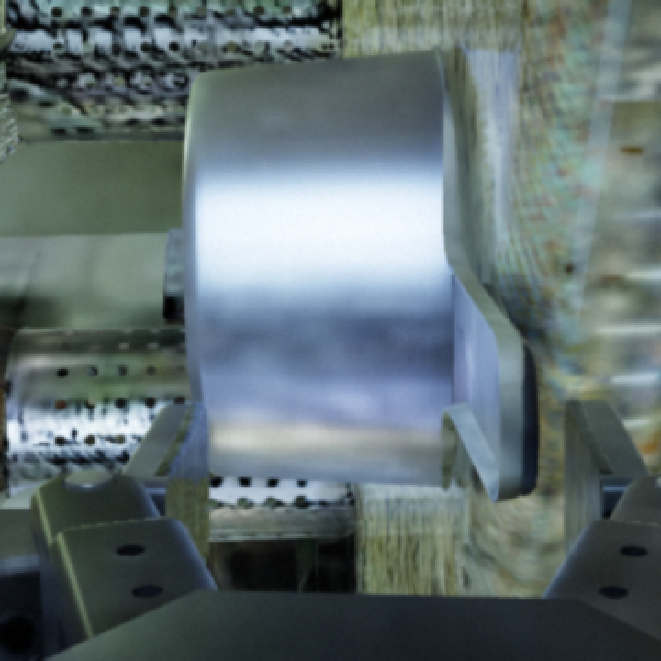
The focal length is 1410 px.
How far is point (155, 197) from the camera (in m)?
1.01
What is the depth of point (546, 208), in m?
0.20
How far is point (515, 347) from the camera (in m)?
0.18
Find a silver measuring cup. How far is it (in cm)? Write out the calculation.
Position in the image: (346, 302)
Edge pixels: (326, 59), (375, 484)
Size in the image = √((375 − 326)² + (484 − 59)²) = 428 px
True size ≈ 7.8 cm
Distance from the camera = focal length × true size ÷ size in the image = 1410 × 7.8 ÷ 428 = 25.7 cm
